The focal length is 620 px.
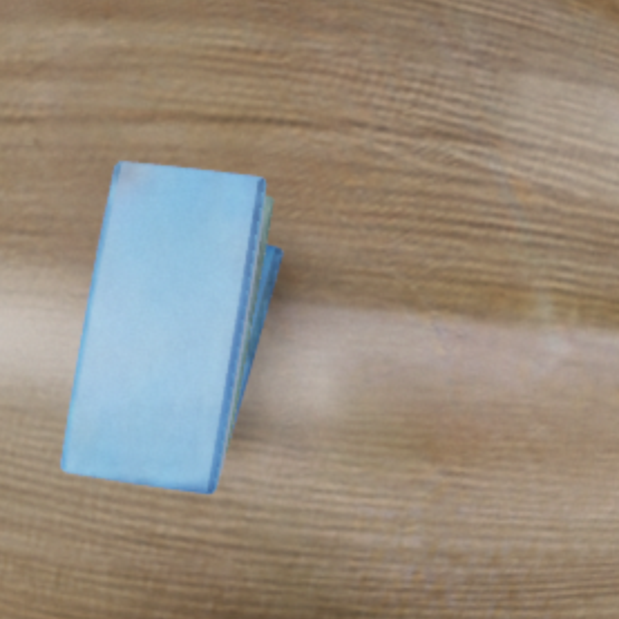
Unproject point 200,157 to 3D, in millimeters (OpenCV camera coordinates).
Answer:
(-36, -52, 203)

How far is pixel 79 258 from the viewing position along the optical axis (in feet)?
0.635

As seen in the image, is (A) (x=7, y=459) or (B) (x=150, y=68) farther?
(B) (x=150, y=68)

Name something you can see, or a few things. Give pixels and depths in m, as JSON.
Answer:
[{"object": "blue rectangular block", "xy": [179, 354], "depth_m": 0.107}]

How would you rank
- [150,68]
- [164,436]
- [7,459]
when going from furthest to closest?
[150,68] > [7,459] > [164,436]

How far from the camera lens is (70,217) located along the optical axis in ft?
0.638

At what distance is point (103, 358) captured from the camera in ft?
0.346

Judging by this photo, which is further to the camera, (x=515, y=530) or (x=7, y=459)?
(x=515, y=530)

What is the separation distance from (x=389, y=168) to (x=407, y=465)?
0.101m

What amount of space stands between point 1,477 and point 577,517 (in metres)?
0.206

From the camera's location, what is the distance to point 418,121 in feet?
0.706

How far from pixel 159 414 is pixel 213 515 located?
9.8 cm

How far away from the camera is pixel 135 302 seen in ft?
0.352

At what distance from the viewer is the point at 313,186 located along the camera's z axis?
0.207m

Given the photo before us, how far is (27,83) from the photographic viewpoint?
197mm

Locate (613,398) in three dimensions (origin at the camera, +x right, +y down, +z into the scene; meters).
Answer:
(0.116, 0.032, 0.215)

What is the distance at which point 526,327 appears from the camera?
21.2 cm

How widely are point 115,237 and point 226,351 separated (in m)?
0.029
